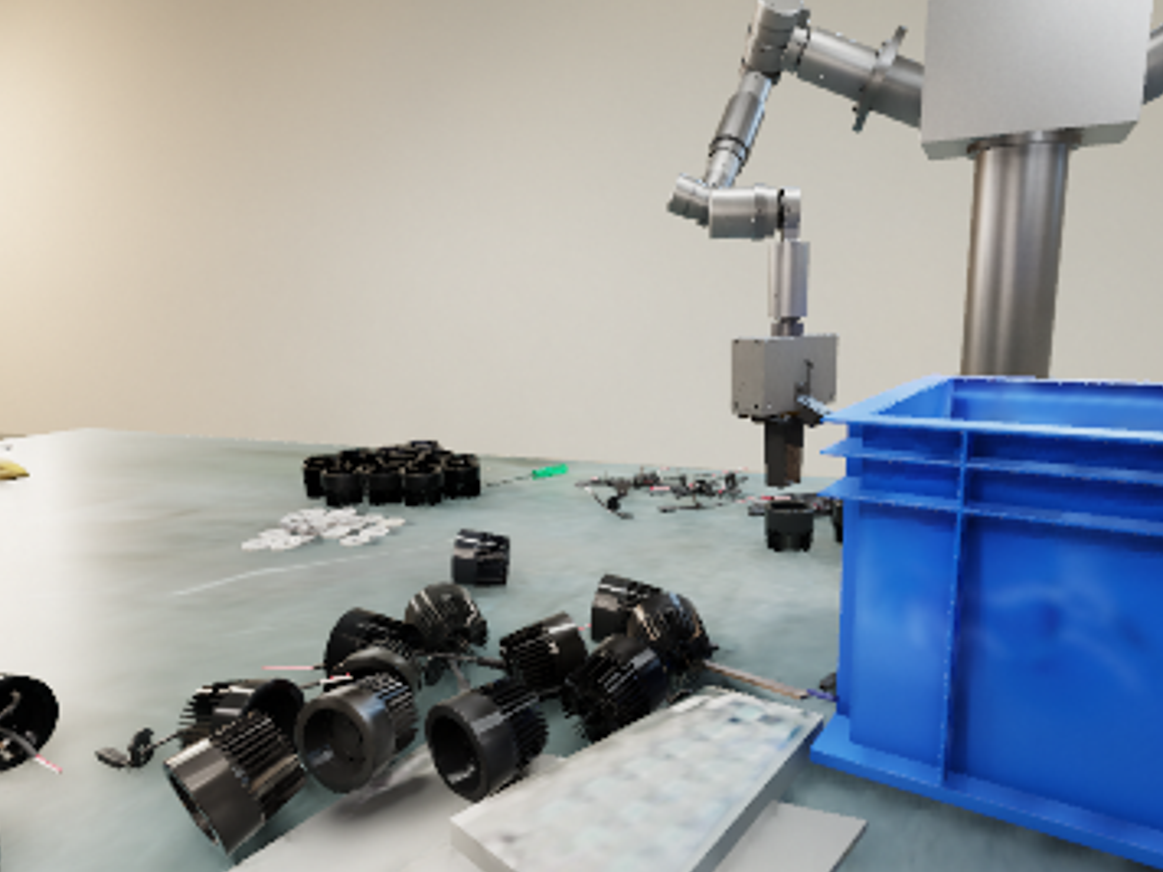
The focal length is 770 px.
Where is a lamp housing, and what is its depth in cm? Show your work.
Location: (635, 687)
Endpoints: (562, 710), (659, 661)
Size in pixels = √((659 − 562)² + (710 − 661)²) = 109 px
Real size ≈ 7.4 cm
Depth = focal length × real size / size in pixels = 770 × 7.4 / 109 = 52.3 cm
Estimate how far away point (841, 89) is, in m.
1.278
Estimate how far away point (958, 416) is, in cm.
65.3
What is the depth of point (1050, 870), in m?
0.390
